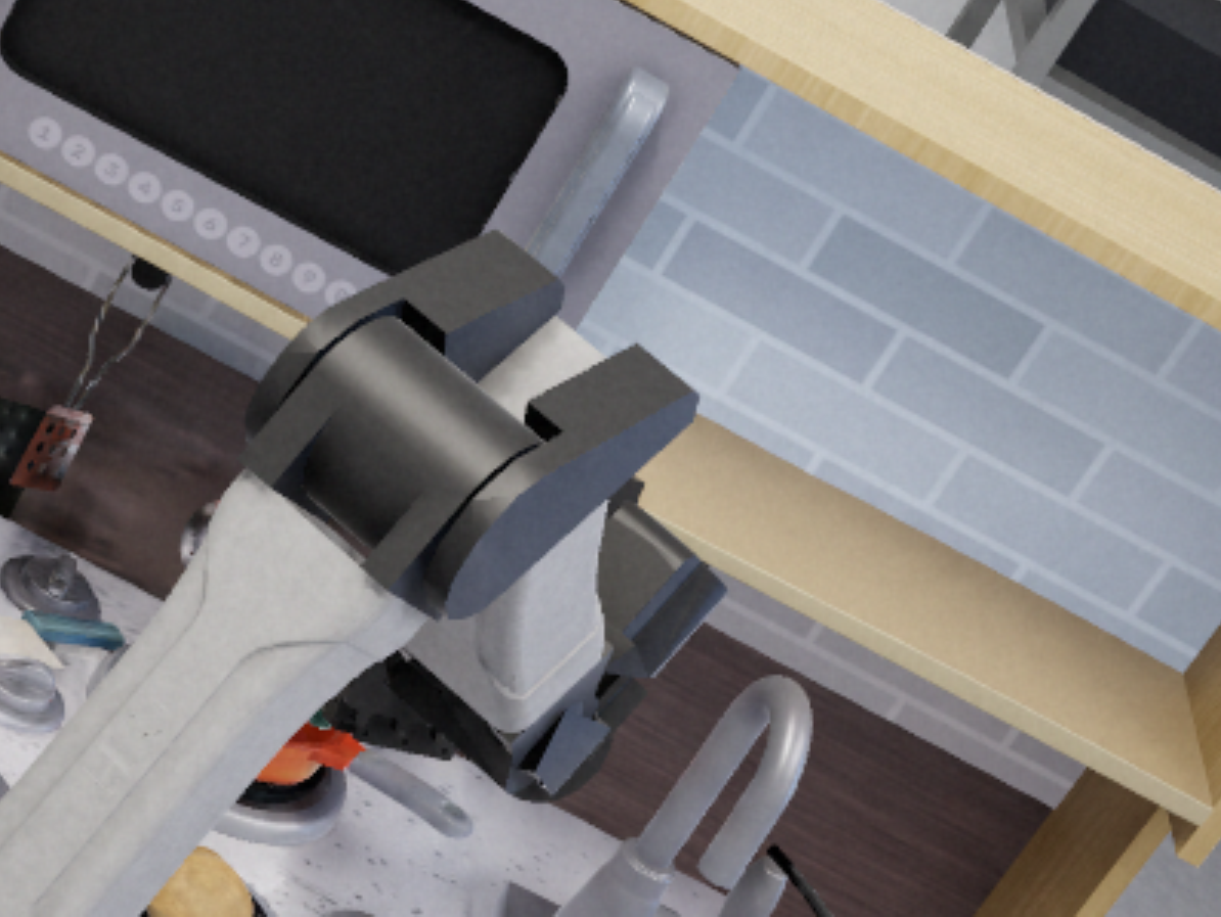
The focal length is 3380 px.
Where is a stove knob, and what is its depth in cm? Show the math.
Position in the image: (56, 575)
Opposite edges: (26, 564), (92, 597)
Size in the image = √((92 - 26)² + (597 - 564)²) = 74 px
Real size ≈ 3.6 cm
Depth = focal length × real size / size in the image = 3380 × 3.6 / 74 = 164.4 cm
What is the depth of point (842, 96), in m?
1.405
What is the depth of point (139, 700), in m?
1.049
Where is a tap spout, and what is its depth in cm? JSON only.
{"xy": [722, 869], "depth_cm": 149.9}
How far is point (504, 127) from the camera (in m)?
1.434
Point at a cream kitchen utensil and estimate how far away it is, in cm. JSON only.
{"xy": [10, 633], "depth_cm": 159.0}
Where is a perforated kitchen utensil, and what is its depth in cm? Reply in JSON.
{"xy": [72, 421], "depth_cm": 161.6}
